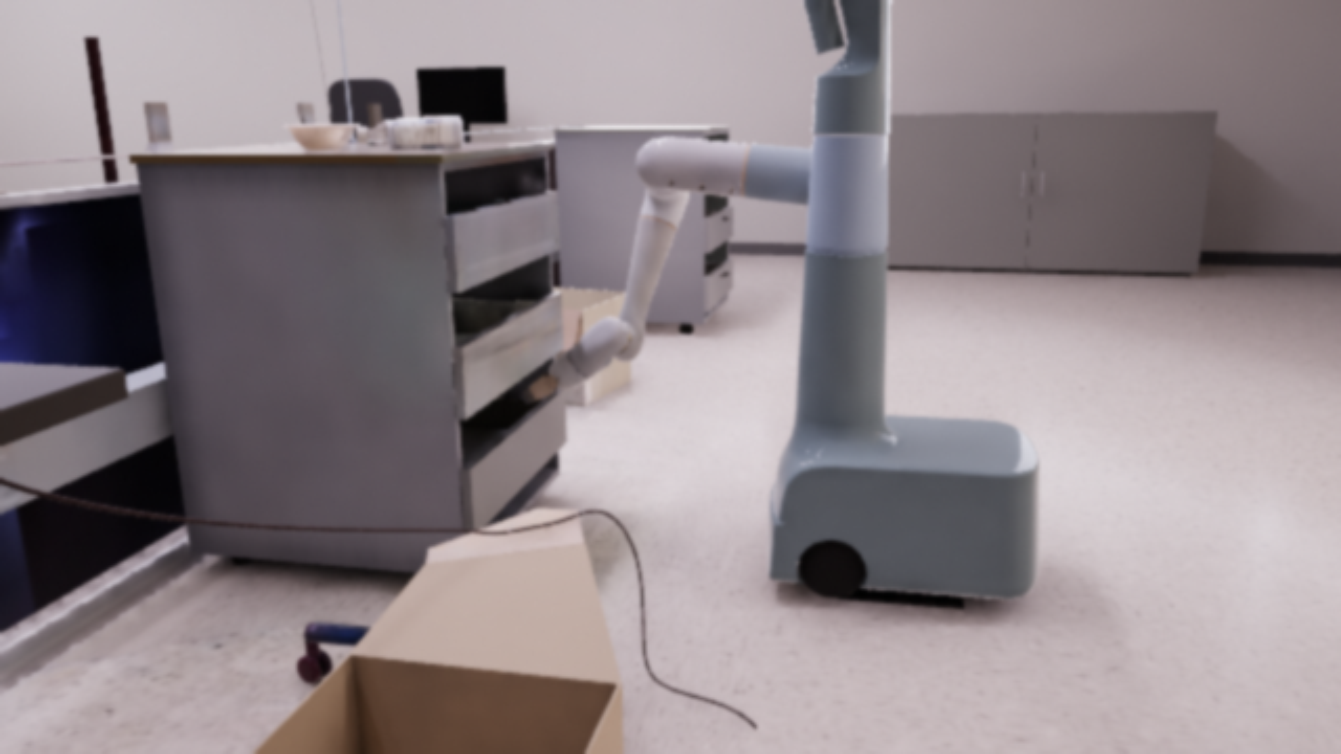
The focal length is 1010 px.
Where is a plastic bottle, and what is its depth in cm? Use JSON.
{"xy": [403, 126], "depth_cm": 194.2}
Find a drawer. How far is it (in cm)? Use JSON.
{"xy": [489, 346], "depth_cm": 199.1}
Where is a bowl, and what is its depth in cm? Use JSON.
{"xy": [309, 137], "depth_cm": 199.9}
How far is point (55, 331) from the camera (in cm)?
196.4
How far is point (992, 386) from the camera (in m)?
3.484
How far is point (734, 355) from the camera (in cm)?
396.4
